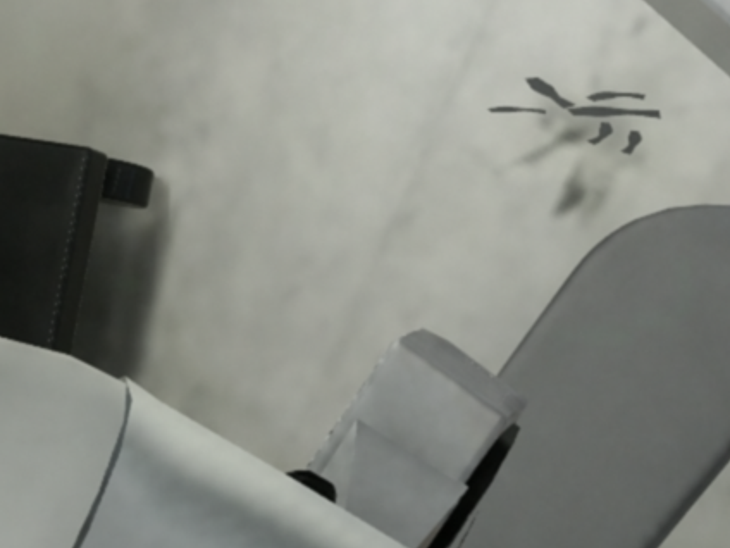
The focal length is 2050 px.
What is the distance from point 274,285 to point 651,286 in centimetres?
74.0

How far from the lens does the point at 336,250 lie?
1.256m

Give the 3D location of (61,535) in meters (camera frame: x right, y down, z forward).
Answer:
(-0.030, 0.026, 0.212)

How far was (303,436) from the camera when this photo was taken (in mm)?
1249

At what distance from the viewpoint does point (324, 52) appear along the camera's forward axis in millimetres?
1274

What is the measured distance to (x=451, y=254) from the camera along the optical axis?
1.232 m

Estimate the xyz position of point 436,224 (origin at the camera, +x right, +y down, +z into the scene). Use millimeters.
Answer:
(43, -30, 1237)

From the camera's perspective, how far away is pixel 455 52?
4.086 ft

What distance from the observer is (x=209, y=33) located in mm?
1301

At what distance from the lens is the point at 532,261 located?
121.5cm

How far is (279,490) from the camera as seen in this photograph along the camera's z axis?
23.8 cm

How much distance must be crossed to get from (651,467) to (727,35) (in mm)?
272

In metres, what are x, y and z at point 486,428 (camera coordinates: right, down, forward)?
(0.018, 0.023, 0.308)

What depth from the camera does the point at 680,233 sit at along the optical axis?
0.538m

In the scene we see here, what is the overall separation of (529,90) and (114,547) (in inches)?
40.60
